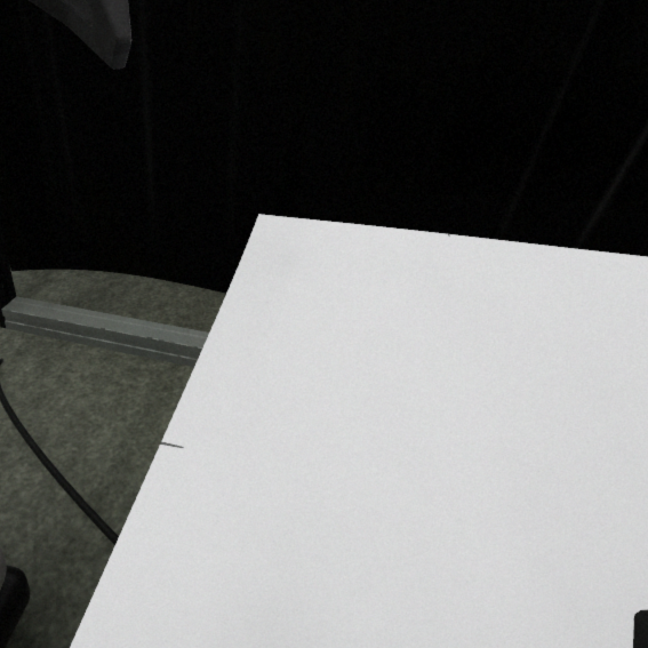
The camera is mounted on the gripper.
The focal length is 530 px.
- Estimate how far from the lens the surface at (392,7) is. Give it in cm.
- 91.3 cm
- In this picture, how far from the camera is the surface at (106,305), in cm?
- 133.0 cm
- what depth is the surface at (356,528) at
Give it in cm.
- 18.3 cm
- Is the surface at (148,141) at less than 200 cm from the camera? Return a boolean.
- true
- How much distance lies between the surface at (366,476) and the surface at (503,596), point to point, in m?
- 0.050 m
